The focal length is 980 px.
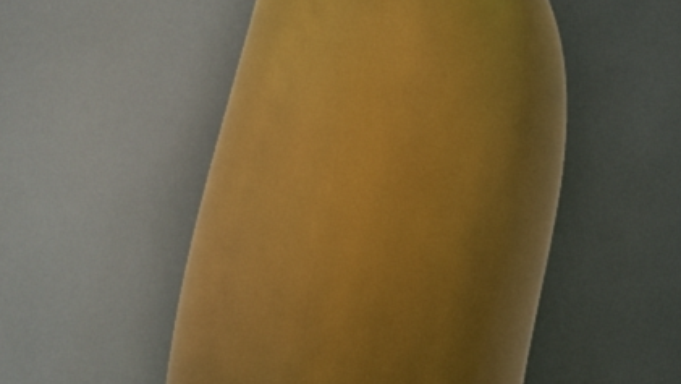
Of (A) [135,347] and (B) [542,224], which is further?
(A) [135,347]

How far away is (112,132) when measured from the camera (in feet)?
0.454

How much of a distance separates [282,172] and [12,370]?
64mm

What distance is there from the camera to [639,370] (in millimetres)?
135

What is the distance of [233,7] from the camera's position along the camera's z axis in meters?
0.140

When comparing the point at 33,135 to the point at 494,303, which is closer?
the point at 494,303

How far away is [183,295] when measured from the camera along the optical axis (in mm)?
101

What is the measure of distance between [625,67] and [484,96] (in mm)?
55

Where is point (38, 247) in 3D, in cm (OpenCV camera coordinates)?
(-4.2, 0.8, 13.7)

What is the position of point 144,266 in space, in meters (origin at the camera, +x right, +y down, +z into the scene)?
(-0.027, 0.010, 0.137)

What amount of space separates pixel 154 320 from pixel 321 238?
2.11 inches

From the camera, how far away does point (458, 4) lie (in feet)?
0.308

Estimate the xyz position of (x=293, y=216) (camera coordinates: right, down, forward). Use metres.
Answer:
(-0.004, 0.002, 0.091)

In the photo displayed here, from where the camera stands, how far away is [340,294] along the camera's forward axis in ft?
0.293

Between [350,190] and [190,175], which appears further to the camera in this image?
[190,175]

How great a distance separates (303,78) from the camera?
93 mm

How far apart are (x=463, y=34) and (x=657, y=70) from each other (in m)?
0.057

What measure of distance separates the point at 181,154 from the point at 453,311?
60mm

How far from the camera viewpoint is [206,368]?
0.093 metres

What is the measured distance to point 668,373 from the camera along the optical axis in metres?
0.135
